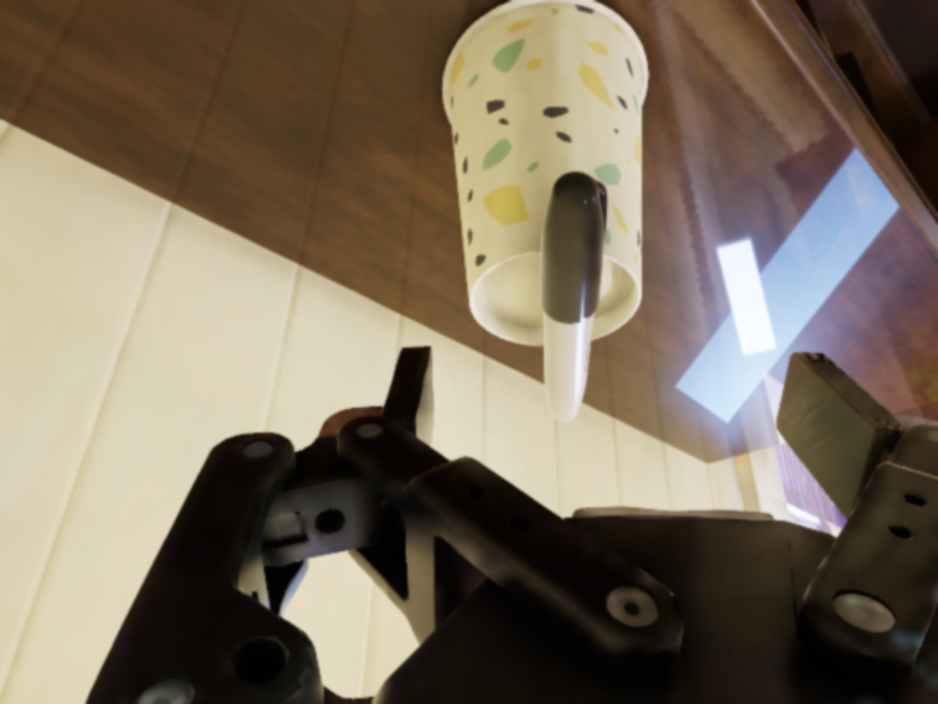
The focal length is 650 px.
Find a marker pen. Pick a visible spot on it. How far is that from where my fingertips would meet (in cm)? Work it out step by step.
Where the fingertips would meet: pixel (598, 363), depth ≈ 17.1 cm
Marker pen: pixel (570, 373), depth ≈ 23.2 cm
Ahead = object depth − fingertip depth = 23.2 − 17.1 = 6.1 cm
Right of the fingertips ≈ 0.2 cm
Down from the fingertips ≈ 0.5 cm
Straight-line distance = √(ahead² + right² + down²) = √(6.1² + 0.2² + 0.5²) = 6.1 cm
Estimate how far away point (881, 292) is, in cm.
39.8
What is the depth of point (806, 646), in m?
0.073
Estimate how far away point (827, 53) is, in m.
0.393
